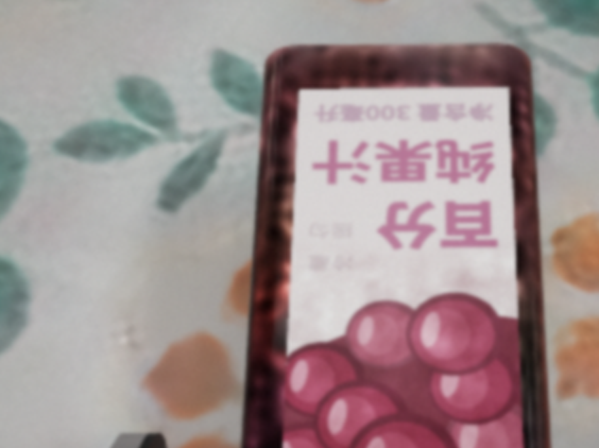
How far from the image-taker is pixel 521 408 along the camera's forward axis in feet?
0.404

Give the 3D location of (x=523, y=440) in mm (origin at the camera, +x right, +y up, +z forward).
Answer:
(38, -36, 121)

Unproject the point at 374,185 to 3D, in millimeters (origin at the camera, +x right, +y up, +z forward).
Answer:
(14, 7, 145)

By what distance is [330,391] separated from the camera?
0.130 metres

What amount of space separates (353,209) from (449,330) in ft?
0.096

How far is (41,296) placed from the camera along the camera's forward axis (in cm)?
21.1

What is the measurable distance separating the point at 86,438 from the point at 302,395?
0.085 meters

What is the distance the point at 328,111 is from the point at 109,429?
0.323ft

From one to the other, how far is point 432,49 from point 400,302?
53 mm

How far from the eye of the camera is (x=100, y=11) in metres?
0.245

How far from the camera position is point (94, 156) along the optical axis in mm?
226

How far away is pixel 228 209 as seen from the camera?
0.698 feet

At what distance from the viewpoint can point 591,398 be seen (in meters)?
0.176

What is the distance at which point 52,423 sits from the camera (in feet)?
0.644

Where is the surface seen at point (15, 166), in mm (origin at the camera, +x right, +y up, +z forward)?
(-76, 14, 228)

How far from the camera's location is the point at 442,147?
146 mm
